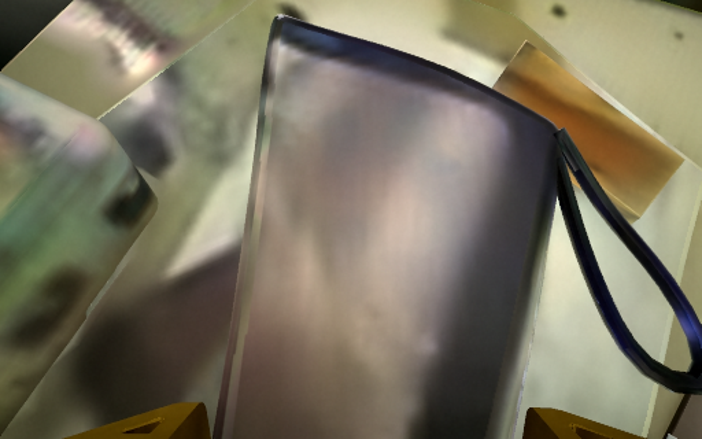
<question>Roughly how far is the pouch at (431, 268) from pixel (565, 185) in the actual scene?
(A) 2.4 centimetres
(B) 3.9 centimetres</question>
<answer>B</answer>
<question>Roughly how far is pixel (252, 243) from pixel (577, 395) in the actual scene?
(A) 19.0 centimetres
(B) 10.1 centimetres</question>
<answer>B</answer>
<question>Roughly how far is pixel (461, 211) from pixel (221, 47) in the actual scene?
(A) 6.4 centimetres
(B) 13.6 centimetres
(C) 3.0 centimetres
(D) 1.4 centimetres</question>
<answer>B</answer>
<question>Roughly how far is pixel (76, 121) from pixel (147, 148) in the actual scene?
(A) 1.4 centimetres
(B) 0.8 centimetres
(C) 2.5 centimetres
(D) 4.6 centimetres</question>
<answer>D</answer>
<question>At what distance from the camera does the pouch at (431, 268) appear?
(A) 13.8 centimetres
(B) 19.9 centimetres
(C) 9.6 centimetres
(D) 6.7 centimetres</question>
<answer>C</answer>
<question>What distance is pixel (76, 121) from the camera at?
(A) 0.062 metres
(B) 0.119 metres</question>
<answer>B</answer>
